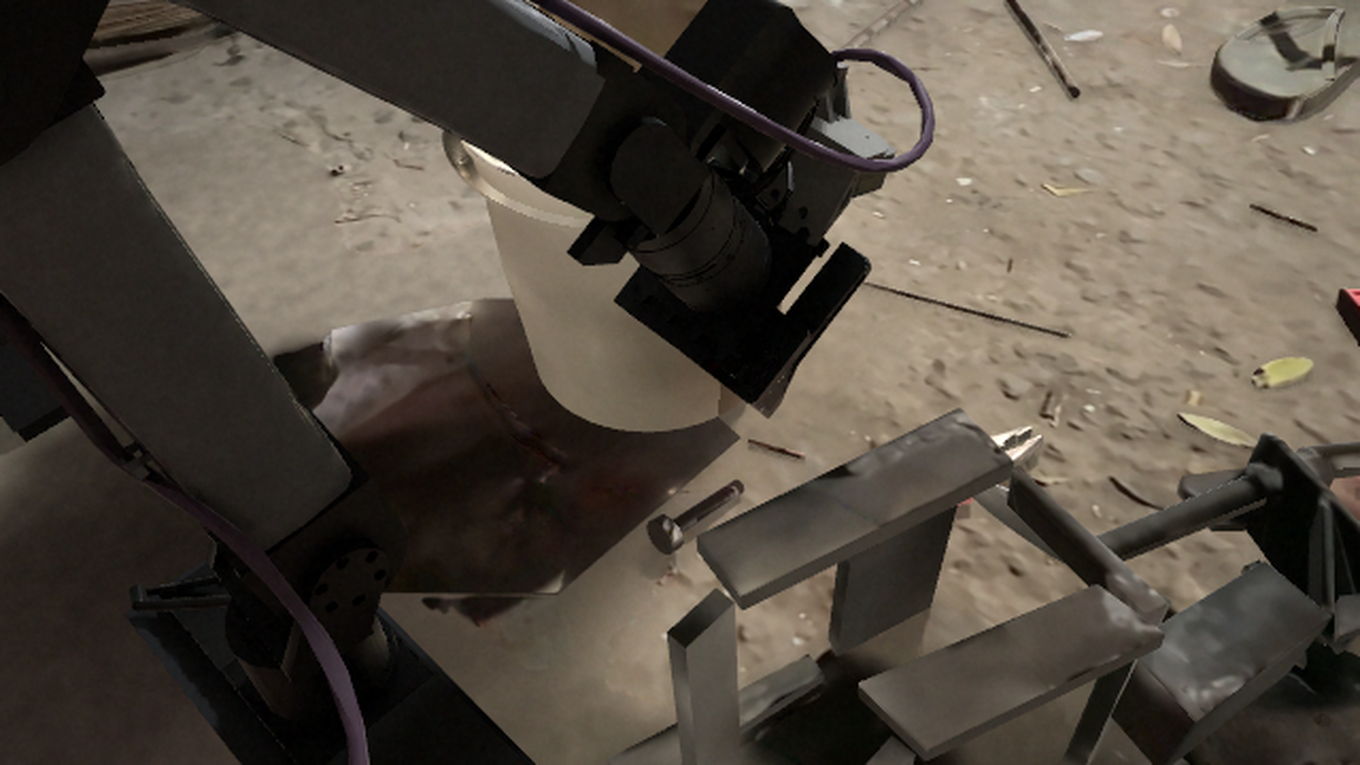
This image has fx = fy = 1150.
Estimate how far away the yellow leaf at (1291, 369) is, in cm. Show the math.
True size ≈ 5.3 cm
Edge pixels: (1251, 380), (1313, 364)
Size in pixels = √((1313 − 1251)² + (380 − 364)²) = 64 px
Distance from the camera = focal length × true size ÷ size in pixels = 1150 × 5.3 ÷ 64 = 95.2 cm
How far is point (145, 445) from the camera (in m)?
0.401
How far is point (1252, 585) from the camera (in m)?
0.622
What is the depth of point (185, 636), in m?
0.596
